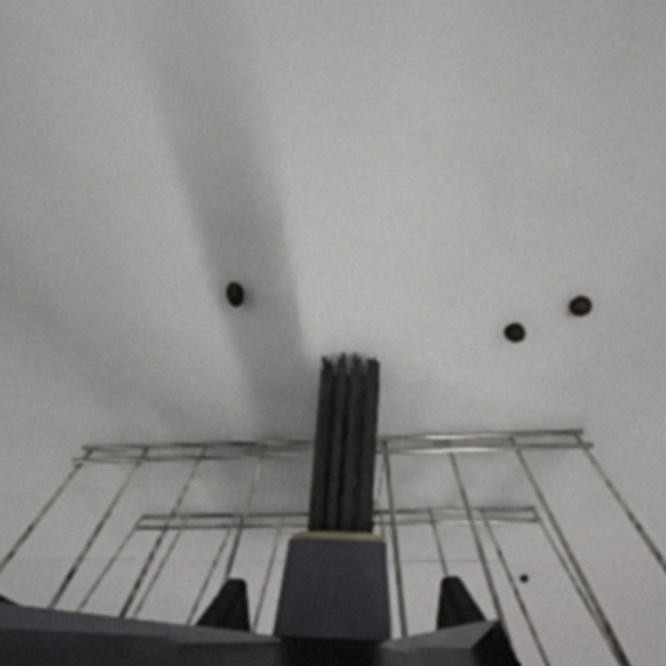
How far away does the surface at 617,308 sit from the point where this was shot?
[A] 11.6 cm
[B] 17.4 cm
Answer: A
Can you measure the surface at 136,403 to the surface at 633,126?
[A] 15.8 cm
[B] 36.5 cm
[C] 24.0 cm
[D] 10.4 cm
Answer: C
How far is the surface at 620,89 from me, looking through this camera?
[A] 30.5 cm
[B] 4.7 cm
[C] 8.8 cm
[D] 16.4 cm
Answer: C
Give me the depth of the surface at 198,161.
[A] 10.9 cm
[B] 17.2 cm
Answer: A
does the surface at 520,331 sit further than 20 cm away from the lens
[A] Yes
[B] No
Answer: B
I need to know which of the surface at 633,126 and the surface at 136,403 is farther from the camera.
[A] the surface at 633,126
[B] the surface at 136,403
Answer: B
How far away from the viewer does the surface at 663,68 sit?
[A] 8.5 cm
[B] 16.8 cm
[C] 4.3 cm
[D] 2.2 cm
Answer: A
